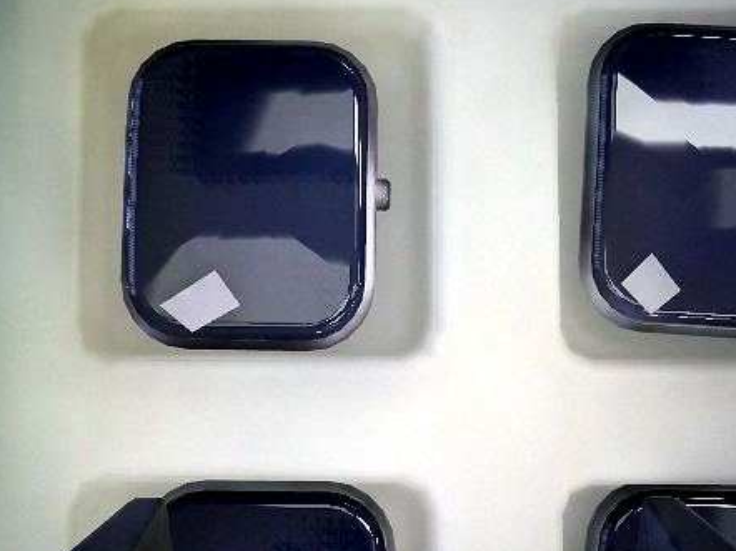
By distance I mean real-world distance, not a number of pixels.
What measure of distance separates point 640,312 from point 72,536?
0.309 feet

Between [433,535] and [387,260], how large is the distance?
0.04m

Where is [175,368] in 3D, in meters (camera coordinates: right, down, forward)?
(-0.030, 0.014, 0.197)

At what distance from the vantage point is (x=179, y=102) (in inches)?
7.99

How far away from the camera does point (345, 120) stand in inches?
7.95

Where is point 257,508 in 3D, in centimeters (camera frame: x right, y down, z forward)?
(-1.7, 3.6, 19.7)

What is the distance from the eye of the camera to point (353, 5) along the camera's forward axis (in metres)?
0.20

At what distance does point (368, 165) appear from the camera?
203mm

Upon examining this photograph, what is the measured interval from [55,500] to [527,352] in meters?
0.07

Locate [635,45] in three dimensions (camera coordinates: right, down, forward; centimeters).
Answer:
(4.2, -3.6, 20.4)

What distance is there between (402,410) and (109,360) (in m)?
0.05

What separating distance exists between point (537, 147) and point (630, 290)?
1.04 inches

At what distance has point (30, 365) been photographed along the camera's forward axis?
197 millimetres

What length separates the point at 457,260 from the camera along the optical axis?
0.648 ft

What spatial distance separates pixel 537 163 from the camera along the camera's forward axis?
0.653 feet

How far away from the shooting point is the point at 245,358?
0.20 meters

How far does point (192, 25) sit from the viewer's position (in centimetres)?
21.0

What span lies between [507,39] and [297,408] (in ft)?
0.22
